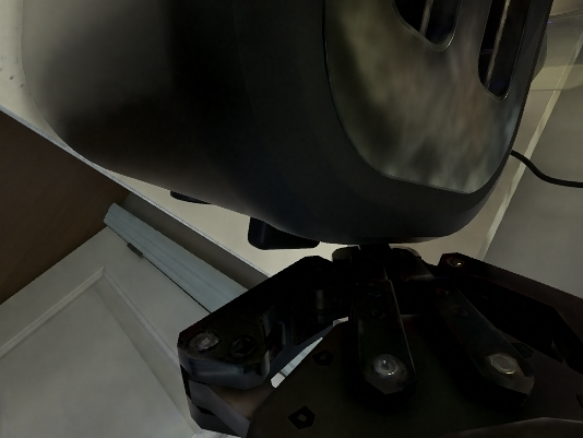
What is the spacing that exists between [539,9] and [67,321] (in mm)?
899

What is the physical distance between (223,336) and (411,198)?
0.062m

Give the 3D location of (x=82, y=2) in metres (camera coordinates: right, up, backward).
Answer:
(-0.055, 0.057, -0.097)

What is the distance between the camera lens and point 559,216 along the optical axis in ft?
1.176

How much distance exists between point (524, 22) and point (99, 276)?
0.946 metres

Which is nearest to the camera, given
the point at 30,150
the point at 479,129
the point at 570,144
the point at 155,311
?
the point at 479,129

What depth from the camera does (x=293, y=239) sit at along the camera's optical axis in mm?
140

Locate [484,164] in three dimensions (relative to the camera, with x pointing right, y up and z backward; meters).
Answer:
(0.067, 0.019, -0.118)

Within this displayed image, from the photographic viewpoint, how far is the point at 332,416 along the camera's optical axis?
0.070 m

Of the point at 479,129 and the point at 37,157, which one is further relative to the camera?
the point at 37,157

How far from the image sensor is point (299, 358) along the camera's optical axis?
44.0cm

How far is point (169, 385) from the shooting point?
0.527 meters

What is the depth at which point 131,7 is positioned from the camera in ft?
0.238

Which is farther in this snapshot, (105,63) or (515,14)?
(515,14)

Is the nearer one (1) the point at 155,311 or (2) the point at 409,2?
(2) the point at 409,2

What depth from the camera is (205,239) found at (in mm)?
733

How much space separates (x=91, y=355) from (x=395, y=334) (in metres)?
0.716

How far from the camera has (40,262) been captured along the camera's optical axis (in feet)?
3.294

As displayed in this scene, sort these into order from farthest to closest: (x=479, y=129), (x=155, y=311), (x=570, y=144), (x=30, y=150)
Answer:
(x=30, y=150) → (x=155, y=311) → (x=570, y=144) → (x=479, y=129)

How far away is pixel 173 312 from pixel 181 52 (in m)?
0.642

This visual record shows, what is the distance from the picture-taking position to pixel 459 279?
11.6 cm

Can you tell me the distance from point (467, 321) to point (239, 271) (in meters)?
0.555

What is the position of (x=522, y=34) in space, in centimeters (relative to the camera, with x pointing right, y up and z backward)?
(7.8, 6.2, -11.5)
